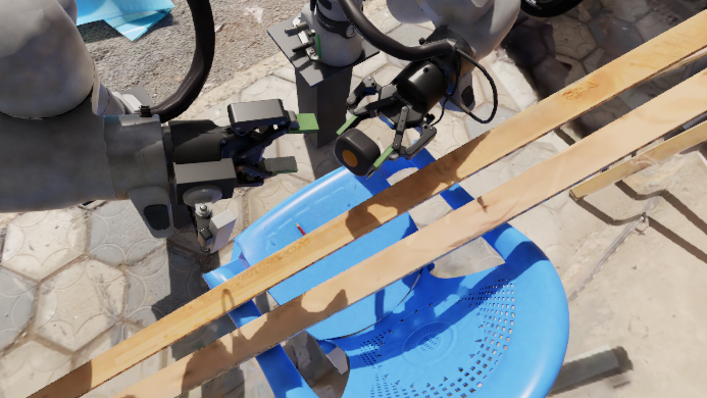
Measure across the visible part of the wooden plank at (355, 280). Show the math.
Actual size ≈ 5.7 cm
Opposite edges: (349, 267), (365, 297)
Size in the image = √((365 − 349)² + (297 − 267)²) = 34 px
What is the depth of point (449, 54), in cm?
50.2
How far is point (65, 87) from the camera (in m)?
0.281
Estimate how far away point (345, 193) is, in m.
0.935
